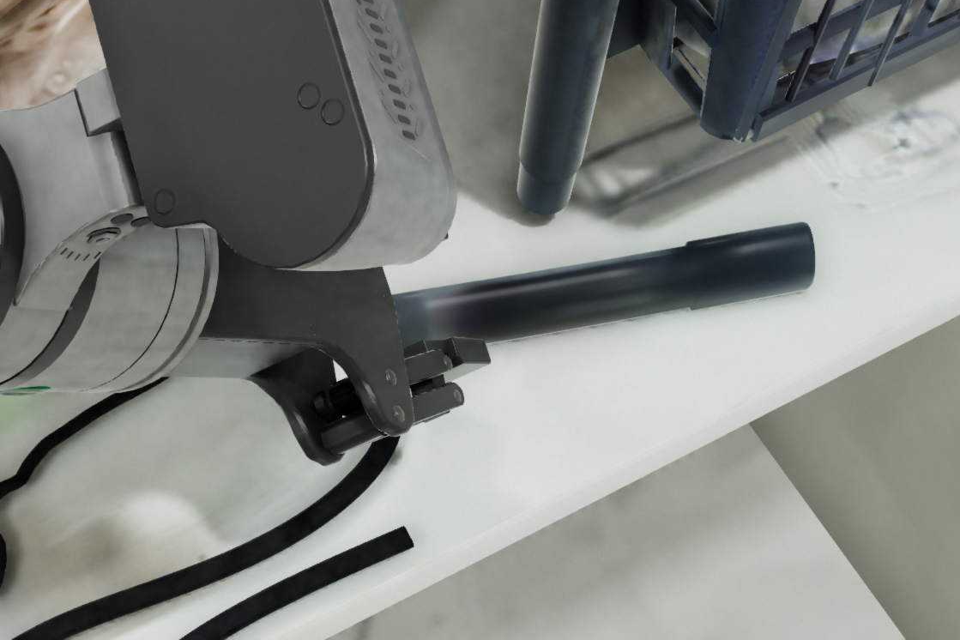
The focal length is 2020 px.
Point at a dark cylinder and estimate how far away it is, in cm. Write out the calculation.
Position in the image: (708, 274)
Endpoints: (601, 260), (612, 322)
Size in the image = √((612 − 601)² + (322 − 260)²) = 63 px
Physical size ≈ 2.0 cm
Distance = focal length × physical size ÷ size in the image = 2020 × 2.0 ÷ 63 = 64.1 cm
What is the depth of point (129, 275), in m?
0.411
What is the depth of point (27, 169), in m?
0.383
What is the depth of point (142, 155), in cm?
36.9
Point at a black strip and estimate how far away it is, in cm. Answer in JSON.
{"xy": [365, 470], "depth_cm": 59.0}
